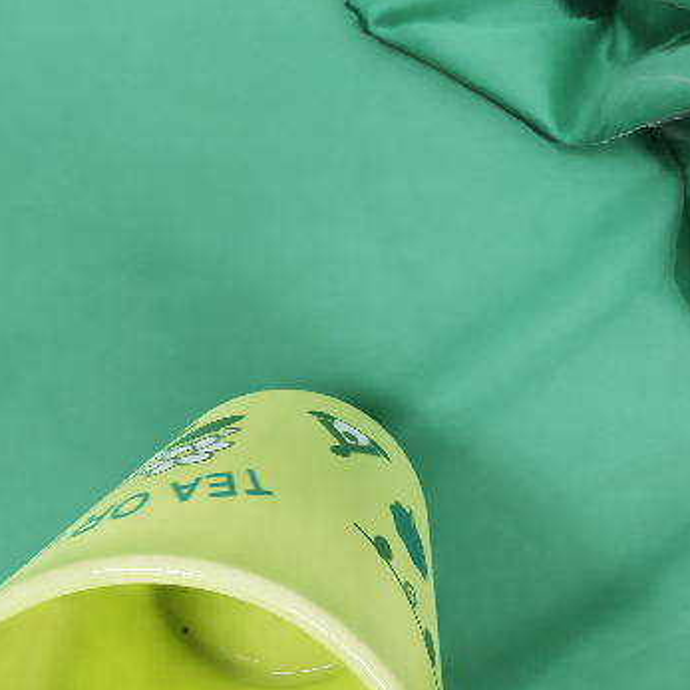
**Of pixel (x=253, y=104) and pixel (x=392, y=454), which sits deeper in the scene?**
pixel (x=253, y=104)

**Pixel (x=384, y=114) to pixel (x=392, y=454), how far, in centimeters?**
11.7 cm

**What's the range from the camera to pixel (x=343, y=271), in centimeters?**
21.6 cm

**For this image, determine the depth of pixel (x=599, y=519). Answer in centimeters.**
22.0 cm

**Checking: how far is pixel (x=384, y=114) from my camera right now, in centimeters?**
20.4 cm

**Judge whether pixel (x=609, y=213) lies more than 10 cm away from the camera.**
yes

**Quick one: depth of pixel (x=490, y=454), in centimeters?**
21.8 cm

